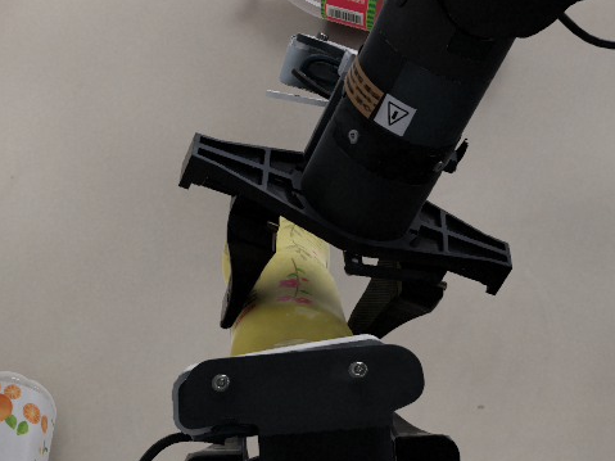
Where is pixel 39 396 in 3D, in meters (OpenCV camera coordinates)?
(-0.168, 0.103, 0.813)

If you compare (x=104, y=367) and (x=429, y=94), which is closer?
(x=429, y=94)

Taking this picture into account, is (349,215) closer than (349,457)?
No

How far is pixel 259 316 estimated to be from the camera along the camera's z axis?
617mm

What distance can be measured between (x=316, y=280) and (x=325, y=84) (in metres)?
0.099

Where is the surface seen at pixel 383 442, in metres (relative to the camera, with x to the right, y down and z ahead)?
(0.026, 0.072, 0.443)

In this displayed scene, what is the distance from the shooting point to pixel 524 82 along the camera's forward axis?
106.4 centimetres

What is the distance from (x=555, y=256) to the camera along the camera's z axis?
37.60 inches

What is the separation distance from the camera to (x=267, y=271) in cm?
66.6

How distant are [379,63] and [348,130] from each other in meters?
0.035

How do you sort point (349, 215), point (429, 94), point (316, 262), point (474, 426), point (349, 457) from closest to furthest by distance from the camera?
point (349, 457), point (429, 94), point (349, 215), point (316, 262), point (474, 426)

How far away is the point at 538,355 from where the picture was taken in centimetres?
90.2

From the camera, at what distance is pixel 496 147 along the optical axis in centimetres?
102.0

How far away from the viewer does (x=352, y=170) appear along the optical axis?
57.9cm

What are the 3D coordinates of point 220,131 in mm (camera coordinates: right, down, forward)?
(-69, -78, 1024)

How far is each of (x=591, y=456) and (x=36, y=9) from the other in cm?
59.1

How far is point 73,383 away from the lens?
0.879m

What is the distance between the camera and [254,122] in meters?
1.031

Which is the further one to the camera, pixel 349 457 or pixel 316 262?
pixel 316 262

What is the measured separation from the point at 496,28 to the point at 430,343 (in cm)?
40.7

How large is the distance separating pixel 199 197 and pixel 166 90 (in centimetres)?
11.6

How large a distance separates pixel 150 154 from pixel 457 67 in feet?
1.637

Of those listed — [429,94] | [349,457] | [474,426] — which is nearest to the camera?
[349,457]
